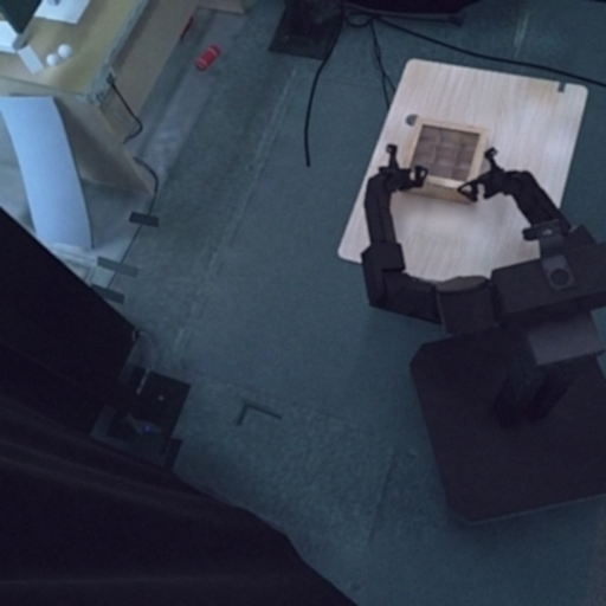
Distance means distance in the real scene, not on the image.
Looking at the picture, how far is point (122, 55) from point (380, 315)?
1.472m

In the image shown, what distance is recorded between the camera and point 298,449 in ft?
8.053

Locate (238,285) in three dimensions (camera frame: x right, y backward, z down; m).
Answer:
(-0.274, -2.762, -0.073)

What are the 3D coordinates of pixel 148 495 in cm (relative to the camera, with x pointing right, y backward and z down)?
(-31.8, -134.1, 39.6)

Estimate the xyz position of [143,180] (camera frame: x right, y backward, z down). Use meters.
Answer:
(-0.715, -2.921, -0.550)

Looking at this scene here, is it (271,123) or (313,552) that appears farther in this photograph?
(271,123)

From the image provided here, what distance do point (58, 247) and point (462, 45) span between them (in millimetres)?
2107

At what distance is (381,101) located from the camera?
3.017 metres

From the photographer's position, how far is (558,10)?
3061 millimetres

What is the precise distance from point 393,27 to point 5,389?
246.3cm

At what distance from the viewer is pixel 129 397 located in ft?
7.960

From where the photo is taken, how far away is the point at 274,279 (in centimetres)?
274.6

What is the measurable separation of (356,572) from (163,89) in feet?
7.899

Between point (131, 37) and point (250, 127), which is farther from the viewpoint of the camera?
point (250, 127)

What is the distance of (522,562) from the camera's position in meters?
2.190

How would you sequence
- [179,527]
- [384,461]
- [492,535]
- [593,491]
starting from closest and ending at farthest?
[179,527], [593,491], [492,535], [384,461]

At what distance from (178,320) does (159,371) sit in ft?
0.752

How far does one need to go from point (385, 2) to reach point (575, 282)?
2.281 metres

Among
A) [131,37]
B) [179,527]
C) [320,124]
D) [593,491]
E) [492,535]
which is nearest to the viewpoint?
[179,527]

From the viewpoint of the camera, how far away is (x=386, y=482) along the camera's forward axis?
7.738 ft

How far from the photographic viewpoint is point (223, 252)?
2.836 metres

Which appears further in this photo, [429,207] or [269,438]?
[269,438]

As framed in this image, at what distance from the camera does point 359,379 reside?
2.522m
